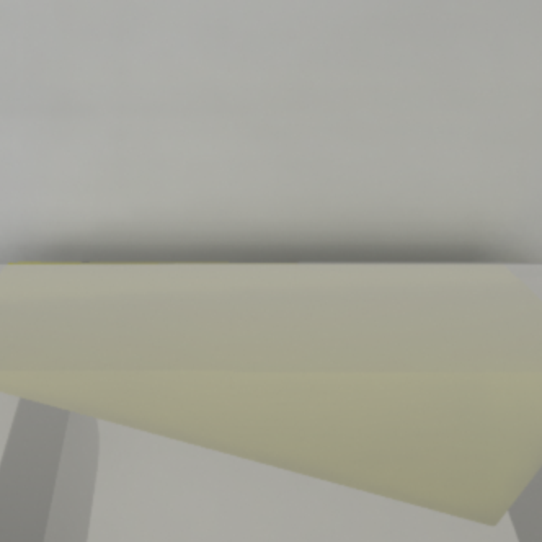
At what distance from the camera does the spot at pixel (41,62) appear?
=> Approximately 91 millimetres
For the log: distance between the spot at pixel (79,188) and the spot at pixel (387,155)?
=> Approximately 45 millimetres
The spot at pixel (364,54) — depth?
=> Approximately 93 millimetres
